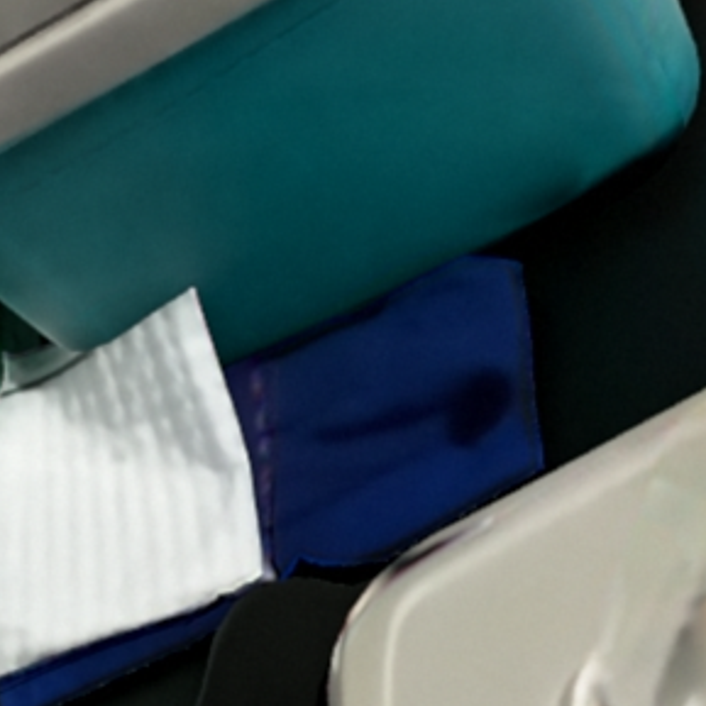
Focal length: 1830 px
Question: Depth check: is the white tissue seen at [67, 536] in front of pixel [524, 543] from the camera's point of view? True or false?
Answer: false

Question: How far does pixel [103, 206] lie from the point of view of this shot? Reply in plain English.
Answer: Somewhere near 21.7 inches.

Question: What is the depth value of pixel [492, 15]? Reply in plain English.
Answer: Roughly 20.4 inches.

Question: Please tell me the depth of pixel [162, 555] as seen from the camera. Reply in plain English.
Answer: Roughly 22.5 inches.

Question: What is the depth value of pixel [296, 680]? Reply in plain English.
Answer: Depth: 19.9 inches.

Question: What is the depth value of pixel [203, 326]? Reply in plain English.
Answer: Close to 22.9 inches.

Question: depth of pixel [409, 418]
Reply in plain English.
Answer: It's about 22.0 inches away.

